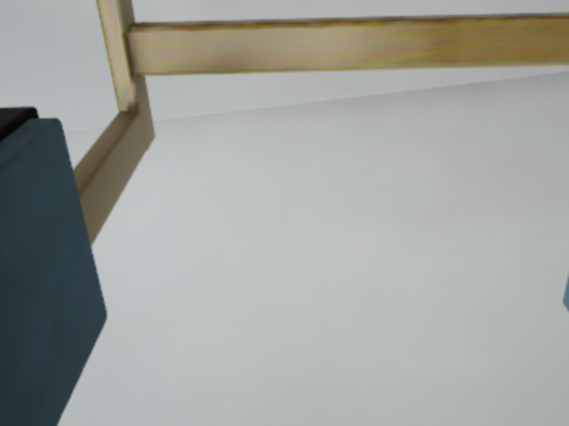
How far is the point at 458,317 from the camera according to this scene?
484 millimetres

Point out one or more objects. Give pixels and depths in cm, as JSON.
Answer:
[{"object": "wooden rack", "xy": [208, 42], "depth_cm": 23.5}]

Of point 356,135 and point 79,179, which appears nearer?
point 79,179

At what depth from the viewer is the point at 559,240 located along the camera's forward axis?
1.567 feet

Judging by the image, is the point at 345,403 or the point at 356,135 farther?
the point at 356,135

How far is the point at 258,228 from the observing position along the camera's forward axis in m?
0.552

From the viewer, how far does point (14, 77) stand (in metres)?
0.513

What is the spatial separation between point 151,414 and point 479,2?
1.466 feet

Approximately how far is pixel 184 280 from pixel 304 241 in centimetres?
12.3

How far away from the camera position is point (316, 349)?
0.509 metres

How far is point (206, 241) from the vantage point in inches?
22.15

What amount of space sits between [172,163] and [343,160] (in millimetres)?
177

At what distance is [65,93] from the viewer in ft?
1.783

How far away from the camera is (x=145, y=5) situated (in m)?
0.412

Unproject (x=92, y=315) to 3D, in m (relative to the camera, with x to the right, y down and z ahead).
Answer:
(-0.024, 0.013, 0.074)

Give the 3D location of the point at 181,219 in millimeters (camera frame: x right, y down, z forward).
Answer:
(-102, 7, 576)

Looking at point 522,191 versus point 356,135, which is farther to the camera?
point 356,135

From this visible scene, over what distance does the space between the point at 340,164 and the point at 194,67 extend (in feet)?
1.049
